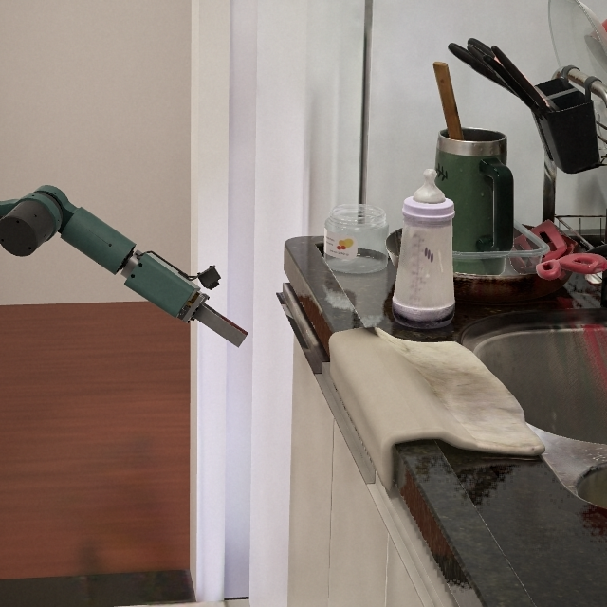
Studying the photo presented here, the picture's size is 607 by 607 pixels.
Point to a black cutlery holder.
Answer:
(576, 156)

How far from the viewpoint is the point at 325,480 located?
2.016m

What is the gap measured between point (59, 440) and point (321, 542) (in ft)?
6.156

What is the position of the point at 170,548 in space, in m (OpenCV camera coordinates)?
(-0.269, 0.495, 3.338)

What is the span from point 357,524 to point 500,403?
0.825ft

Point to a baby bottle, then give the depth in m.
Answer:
[416,279], 1.896 m

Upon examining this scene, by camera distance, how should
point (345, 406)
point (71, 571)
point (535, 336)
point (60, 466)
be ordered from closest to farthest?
point (345, 406) < point (535, 336) < point (71, 571) < point (60, 466)

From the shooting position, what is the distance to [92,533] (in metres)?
3.394

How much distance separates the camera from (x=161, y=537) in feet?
11.106

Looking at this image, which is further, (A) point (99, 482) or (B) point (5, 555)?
(A) point (99, 482)

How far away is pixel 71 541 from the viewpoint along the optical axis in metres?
3.359

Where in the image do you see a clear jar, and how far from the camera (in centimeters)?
(368, 254), 210.1 centimeters

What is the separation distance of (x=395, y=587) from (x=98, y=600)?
5.209 ft

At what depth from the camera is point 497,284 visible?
1981 mm

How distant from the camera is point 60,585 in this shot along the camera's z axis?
10.431 feet

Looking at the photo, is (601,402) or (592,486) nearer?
(592,486)

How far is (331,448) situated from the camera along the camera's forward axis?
77.60 inches

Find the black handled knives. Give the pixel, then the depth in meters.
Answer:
(507, 75), 1.980 meters

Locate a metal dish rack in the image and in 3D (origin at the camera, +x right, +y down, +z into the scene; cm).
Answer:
(550, 193), at (32.7, -14.6, 219.2)

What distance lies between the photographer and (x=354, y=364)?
68.18 inches

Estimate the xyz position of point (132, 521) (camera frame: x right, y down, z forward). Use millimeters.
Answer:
(-357, 454, 3452)

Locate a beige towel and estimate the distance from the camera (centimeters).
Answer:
(429, 405), 162.4 centimeters

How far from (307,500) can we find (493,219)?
1.464ft
